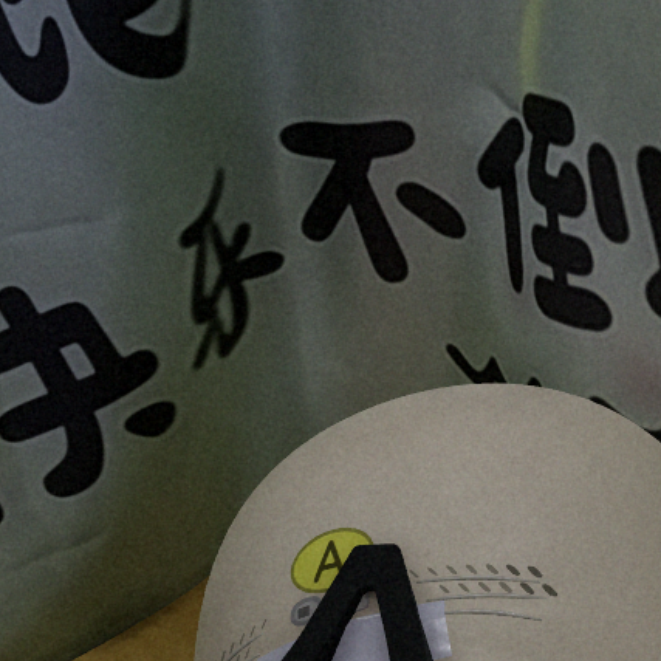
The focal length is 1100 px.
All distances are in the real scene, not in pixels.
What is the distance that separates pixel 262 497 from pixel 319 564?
0.06m

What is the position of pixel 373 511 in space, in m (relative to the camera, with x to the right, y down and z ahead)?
(0.013, 0.056, 0.338)

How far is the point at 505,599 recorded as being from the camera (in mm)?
307

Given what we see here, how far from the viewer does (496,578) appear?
1.020ft

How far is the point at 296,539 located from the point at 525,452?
0.08 meters

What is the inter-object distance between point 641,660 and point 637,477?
68 mm

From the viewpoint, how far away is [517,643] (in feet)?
0.98

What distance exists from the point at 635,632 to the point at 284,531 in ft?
0.38

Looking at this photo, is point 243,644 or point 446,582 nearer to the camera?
point 446,582

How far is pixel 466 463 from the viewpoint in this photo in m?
0.34

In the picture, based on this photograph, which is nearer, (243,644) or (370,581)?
(370,581)

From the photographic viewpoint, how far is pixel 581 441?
354mm

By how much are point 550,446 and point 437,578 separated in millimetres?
63

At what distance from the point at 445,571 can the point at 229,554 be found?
0.09m

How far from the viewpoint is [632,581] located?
317 millimetres

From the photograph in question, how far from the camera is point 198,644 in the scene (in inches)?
14.82

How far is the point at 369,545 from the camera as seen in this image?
0.33 metres

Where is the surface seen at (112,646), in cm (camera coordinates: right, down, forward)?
(-13.3, 19.3, 66.5)

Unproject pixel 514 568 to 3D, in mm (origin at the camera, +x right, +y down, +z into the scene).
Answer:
(53, 69, 313)

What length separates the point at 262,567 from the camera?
0.35m
